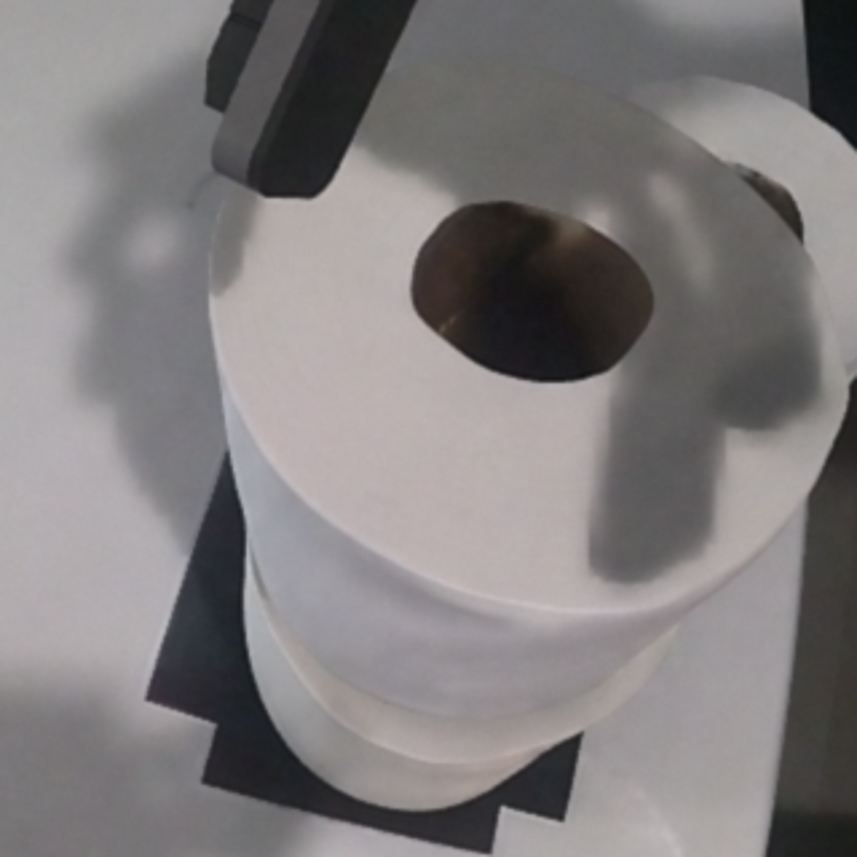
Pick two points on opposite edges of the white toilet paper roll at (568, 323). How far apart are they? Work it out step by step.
Actual size: about 13.3 cm
Edge pixels: (254, 553), (752, 189)
Size in pixels = sqrt((752 - 254)^2 + (553 - 189)^2) = 617 px
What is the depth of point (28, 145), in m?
0.475
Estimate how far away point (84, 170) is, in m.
0.468
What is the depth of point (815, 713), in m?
1.084
